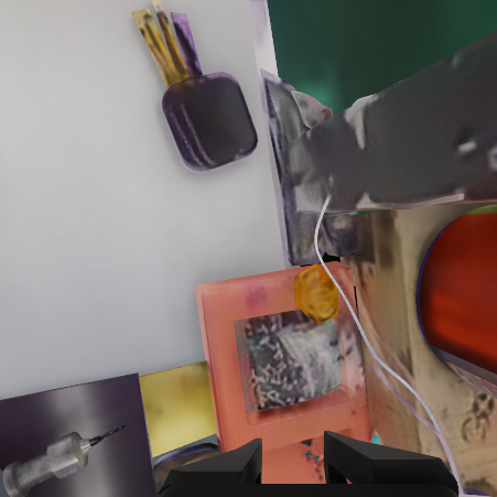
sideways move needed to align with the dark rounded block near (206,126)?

0.044 m left.

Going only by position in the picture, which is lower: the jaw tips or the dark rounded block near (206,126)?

The jaw tips.

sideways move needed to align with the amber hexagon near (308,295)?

0.011 m right.

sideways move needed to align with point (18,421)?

0.139 m left.

